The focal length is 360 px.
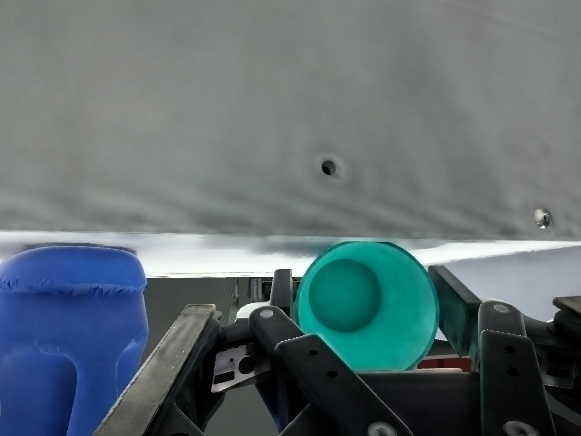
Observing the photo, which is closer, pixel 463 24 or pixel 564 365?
pixel 564 365

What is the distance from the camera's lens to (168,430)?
0.241 ft

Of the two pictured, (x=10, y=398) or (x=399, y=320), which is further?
(x=399, y=320)

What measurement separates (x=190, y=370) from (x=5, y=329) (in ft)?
0.22

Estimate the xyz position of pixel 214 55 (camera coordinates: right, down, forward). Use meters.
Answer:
(-0.023, -0.049, 0.111)

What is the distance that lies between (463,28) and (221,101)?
10.1cm

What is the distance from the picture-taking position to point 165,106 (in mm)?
104

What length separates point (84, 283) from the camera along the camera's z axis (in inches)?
4.85

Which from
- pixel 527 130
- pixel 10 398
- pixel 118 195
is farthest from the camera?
pixel 527 130

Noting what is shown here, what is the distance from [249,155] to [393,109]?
0.05 m

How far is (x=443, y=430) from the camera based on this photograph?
76 mm

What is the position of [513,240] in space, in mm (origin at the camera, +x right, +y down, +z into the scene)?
(78, 8, 128)

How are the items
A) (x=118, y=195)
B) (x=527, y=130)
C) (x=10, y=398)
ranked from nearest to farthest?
(x=118, y=195) → (x=10, y=398) → (x=527, y=130)

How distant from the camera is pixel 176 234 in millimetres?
98

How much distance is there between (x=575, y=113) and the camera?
0.491 ft

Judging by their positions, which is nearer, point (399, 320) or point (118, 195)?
point (118, 195)

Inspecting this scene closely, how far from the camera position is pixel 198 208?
3.95 inches

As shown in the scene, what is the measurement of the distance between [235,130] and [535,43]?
0.436 ft

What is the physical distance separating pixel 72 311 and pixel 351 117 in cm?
11.2

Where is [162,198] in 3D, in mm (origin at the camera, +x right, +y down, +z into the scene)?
(-35, -5, 98)

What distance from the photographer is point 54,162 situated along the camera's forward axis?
0.09 meters

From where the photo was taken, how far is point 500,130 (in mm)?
137
